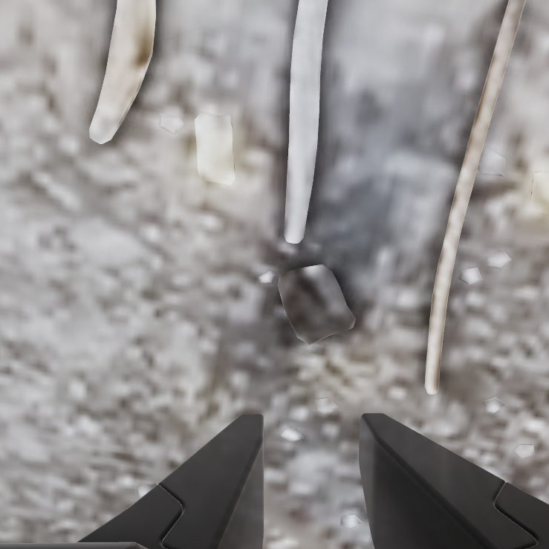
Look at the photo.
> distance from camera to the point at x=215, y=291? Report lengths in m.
0.140 m
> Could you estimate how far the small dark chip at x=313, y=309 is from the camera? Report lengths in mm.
132 mm
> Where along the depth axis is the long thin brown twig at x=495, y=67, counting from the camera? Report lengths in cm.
12.4 cm
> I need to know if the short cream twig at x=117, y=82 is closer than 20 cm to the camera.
Yes
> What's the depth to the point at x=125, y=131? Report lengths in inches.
5.1 in
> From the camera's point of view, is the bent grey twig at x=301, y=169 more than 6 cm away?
Yes
